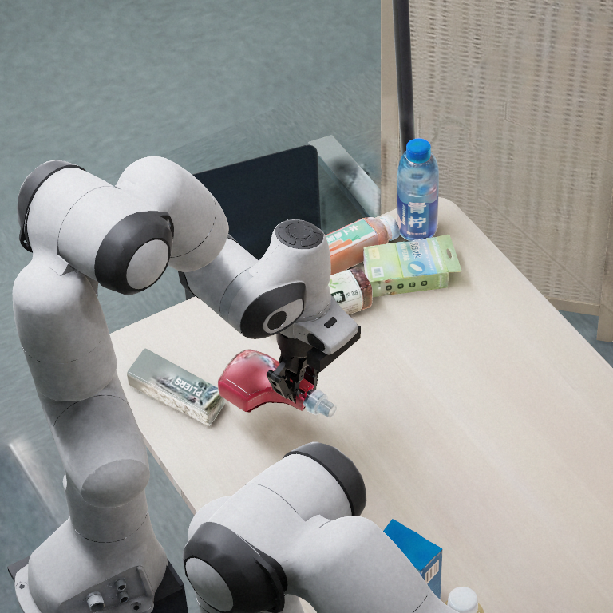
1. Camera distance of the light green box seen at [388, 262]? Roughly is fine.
Approximately 303 centimetres.
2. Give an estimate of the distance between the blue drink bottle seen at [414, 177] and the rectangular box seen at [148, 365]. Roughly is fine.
Close to 54 centimetres.
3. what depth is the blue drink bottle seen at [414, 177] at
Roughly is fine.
About 300 centimetres from the camera.
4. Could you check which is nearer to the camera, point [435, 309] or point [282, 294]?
It looks like point [282, 294] is nearer.
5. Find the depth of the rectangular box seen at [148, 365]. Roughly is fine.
About 290 centimetres from the camera.
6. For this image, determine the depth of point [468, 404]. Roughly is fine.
It's roughly 286 centimetres from the lens.
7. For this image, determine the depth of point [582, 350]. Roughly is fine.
I'd estimate 293 centimetres.
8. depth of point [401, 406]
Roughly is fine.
Around 286 centimetres.
